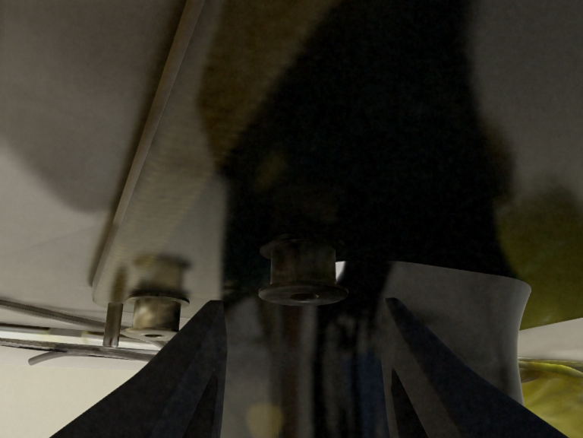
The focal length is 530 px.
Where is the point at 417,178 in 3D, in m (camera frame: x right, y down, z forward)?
(0.022, -0.007, 0.092)

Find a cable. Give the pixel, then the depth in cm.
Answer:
(64, 318), 23.0 cm

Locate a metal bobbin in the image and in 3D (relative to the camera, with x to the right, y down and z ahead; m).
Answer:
(314,285), at (0.005, 0.014, 0.111)

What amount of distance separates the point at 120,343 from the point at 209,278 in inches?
6.38

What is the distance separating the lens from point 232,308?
0.571 feet

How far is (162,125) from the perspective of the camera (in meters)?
0.077

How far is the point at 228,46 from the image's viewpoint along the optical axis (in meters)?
0.060

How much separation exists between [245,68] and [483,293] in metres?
0.111

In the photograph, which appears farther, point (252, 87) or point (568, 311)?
point (568, 311)

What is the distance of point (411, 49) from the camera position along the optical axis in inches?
2.40

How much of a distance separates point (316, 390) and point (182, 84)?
3.68 inches

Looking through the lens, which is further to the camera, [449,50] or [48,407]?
[48,407]

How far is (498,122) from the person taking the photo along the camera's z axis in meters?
0.075

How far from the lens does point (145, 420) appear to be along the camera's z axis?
68 millimetres

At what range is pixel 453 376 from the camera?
0.255 ft

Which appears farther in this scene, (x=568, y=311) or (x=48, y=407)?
(x=48, y=407)

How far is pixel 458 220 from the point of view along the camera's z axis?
0.362 feet

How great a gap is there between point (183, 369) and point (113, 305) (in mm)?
111

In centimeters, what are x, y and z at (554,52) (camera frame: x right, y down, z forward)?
(3.1, -1.9, 6.1)
